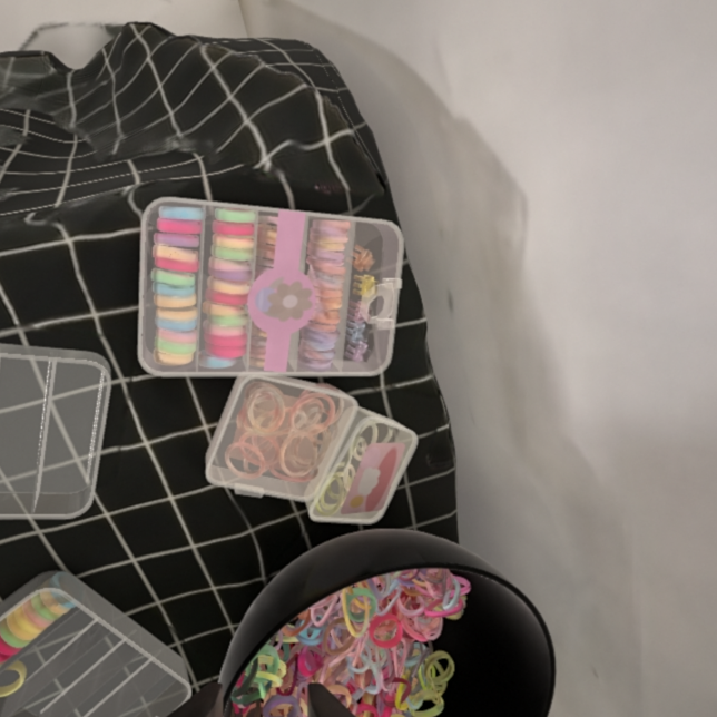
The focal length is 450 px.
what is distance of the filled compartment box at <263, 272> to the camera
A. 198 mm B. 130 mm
A
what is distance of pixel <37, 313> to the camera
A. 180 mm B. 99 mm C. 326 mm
A
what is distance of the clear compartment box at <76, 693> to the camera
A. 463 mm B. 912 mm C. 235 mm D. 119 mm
C
